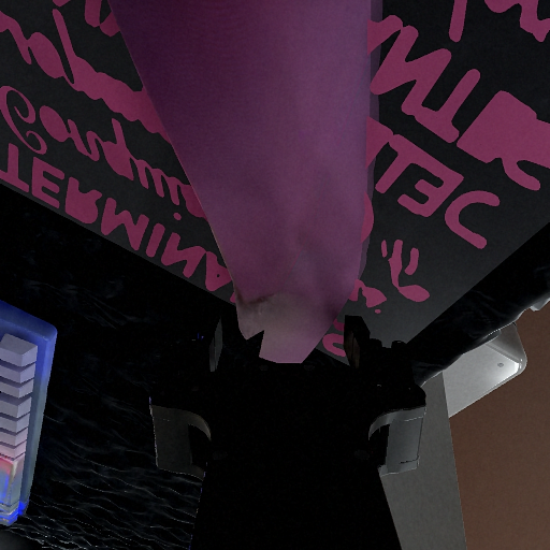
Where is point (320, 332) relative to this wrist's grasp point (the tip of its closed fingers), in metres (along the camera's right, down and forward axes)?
(0.018, -0.001, -0.003)

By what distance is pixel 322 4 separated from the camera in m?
0.119

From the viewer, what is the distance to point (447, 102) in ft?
0.438

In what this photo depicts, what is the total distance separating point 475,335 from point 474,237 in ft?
0.186

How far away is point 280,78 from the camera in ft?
0.415

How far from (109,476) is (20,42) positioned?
13.56 inches

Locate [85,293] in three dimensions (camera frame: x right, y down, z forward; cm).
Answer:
(-10.6, 1.1, 23.1)

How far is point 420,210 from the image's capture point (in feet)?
0.516

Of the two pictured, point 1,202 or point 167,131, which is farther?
point 1,202

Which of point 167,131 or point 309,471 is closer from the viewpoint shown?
point 309,471

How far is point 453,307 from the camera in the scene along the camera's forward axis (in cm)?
18.5

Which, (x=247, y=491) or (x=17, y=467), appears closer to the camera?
(x=247, y=491)

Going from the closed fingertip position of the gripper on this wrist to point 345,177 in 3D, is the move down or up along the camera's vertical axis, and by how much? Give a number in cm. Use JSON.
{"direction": "up", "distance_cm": 6.4}

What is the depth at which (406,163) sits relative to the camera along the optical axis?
14.8 cm

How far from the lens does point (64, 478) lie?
0.389 meters

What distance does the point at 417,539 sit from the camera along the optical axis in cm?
55.4

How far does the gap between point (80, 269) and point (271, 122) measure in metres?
0.143

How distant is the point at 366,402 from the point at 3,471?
1.205ft

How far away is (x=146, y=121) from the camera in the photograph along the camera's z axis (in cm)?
15.9

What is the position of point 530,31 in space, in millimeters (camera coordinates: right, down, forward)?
(73, -70, 118)

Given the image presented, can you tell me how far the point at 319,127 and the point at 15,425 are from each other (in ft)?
0.985

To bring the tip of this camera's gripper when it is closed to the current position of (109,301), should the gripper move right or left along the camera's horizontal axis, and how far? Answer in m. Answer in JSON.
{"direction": "left", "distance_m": 0.097}

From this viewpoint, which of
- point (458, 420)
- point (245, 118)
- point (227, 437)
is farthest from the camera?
point (458, 420)

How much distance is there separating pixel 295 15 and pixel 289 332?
125mm

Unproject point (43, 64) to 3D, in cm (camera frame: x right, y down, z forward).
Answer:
(-8.7, -7.9, 15.4)

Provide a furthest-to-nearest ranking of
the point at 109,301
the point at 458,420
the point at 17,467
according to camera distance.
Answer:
the point at 458,420, the point at 17,467, the point at 109,301

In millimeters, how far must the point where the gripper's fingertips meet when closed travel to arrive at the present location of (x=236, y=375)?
60
